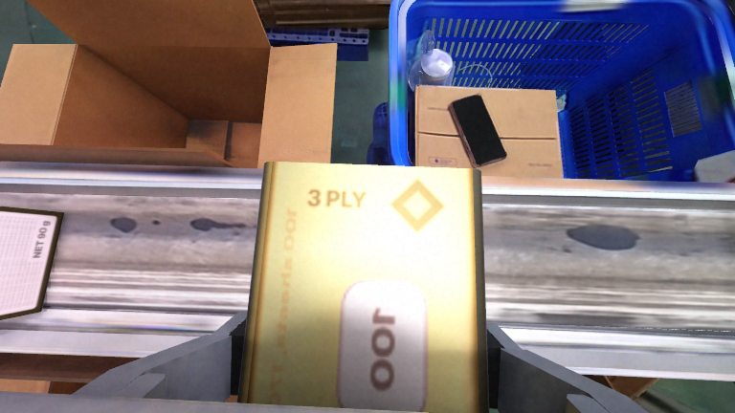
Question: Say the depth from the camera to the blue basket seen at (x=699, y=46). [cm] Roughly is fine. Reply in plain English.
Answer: Relative to the camera, the blue basket seen at (x=699, y=46) sits at a depth of 53 centimeters.

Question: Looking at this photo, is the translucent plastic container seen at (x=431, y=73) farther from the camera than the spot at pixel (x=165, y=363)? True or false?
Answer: true

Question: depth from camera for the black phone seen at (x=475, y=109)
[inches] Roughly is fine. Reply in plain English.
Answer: Relative to the camera, the black phone seen at (x=475, y=109) sits at a depth of 21 inches.

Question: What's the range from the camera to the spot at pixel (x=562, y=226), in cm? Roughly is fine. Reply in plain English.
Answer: The depth of the spot at pixel (x=562, y=226) is 28 centimeters.

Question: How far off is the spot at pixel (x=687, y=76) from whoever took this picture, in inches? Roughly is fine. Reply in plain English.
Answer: The depth of the spot at pixel (x=687, y=76) is 21 inches.

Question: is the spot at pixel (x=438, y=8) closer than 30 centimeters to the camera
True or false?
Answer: false

